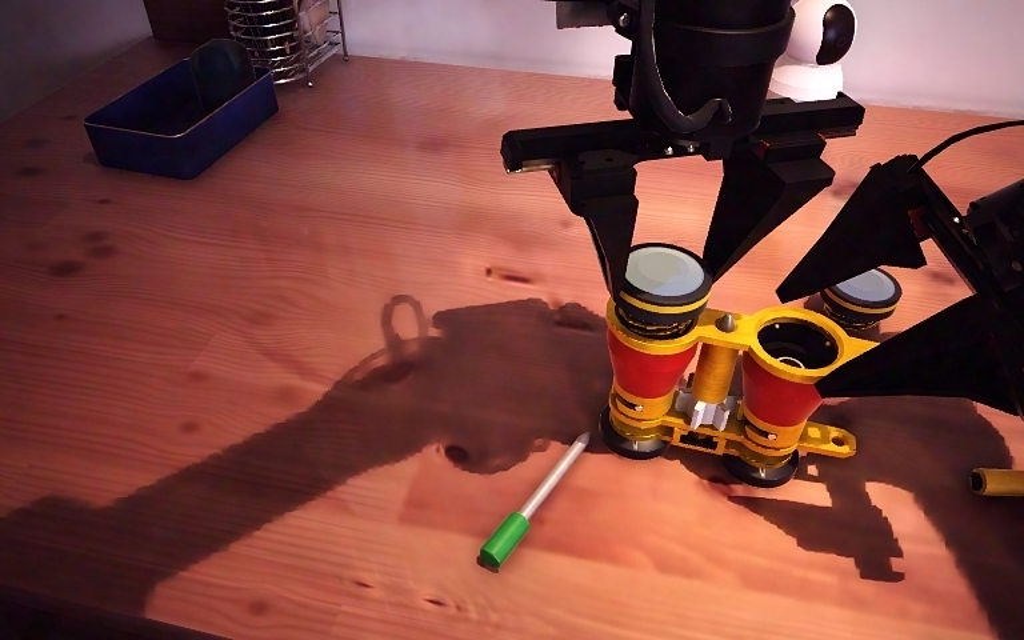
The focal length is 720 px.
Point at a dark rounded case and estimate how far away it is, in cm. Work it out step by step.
Pixel: (231, 58)
Edge pixels: (194, 81), (253, 64)
Size in pixels = sqrt((253 - 194)^2 + (81 - 64)^2) = 61 px
Physical size ≈ 6.0 cm
Distance = focal length * physical size / size in pixels = 720 * 6.0 / 61 = 70.8 cm
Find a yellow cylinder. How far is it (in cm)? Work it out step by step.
Pixel: (704, 386)
Edge pixels: (686, 383), (738, 393)
Size in pixels = sqrt((738 - 686)^2 + (393 - 383)^2) = 53 px
Physical size ≈ 3.0 cm
Distance = focal length * physical size / size in pixels = 720 * 3.0 / 53 = 40.8 cm
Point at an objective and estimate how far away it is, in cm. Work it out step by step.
Pixel: (686, 286)
Edge pixels: (651, 337), (677, 246)
Size in pixels = sqrt((677 - 651)^2 + (337 - 246)^2) = 95 px
Physical size ≈ 5.2 cm
Distance = focal length * physical size / size in pixels = 720 * 5.2 / 95 = 39.4 cm
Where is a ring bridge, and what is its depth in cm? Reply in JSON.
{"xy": [743, 340], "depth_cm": 37.4}
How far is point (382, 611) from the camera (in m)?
0.364
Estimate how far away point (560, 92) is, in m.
0.844
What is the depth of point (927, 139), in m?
0.762
